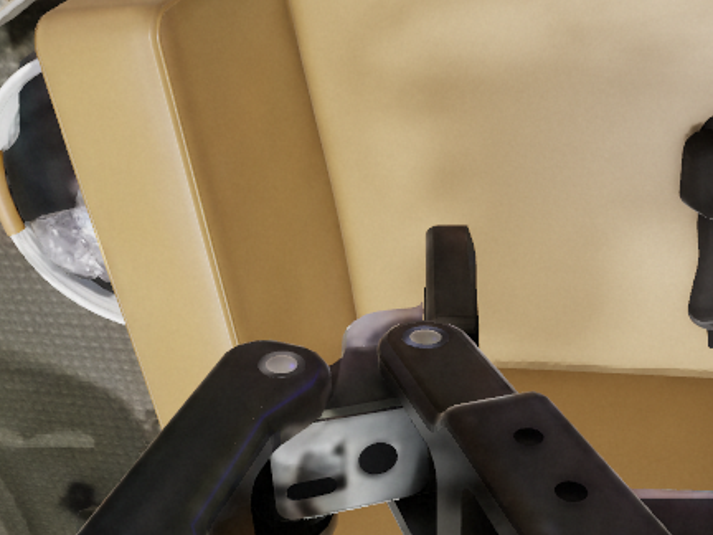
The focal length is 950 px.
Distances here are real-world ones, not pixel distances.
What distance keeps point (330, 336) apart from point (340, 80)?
27.8 cm

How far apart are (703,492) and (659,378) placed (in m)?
0.953

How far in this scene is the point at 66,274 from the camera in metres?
1.332

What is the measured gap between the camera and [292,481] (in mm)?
118

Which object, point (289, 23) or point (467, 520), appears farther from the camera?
point (289, 23)

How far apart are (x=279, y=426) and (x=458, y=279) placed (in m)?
0.043

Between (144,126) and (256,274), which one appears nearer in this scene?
(144,126)

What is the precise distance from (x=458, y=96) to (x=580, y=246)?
0.195 meters

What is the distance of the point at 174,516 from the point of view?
0.093 meters

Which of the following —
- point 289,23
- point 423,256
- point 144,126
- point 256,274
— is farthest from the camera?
point 423,256

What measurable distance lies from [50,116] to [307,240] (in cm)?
42.7

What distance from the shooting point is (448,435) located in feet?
0.326

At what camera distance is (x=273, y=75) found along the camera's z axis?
87.0cm

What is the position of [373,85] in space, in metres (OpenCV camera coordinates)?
(0.016, -0.173, 0.907)

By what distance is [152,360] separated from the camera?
83.9cm

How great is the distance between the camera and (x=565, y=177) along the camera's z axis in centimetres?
90.0

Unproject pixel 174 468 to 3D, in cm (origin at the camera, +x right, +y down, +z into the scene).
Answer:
(-1.9, 2.1, 10.0)

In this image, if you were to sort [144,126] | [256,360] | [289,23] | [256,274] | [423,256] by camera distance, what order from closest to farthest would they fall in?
[256,360] < [144,126] < [256,274] < [289,23] < [423,256]

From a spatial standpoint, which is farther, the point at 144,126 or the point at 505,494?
the point at 144,126

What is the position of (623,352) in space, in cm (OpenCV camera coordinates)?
(28.2, 9.0, 100.1)

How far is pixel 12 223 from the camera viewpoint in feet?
4.200

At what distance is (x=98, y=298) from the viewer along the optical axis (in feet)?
4.374

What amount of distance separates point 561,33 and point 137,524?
0.798m
